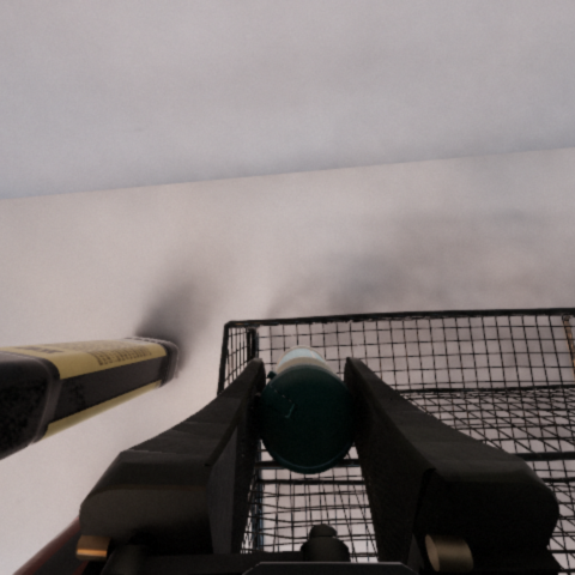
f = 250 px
- To pick up the small seasoning bottle at pixel (297, 419), how wide is it across? Roughly is fine. Say it as you would aloud.
- four centimetres
- Guess how far the small seasoning bottle at pixel (297, 419) is from the lens. Roughly is fine. Say it as you would aloud.
- nine centimetres
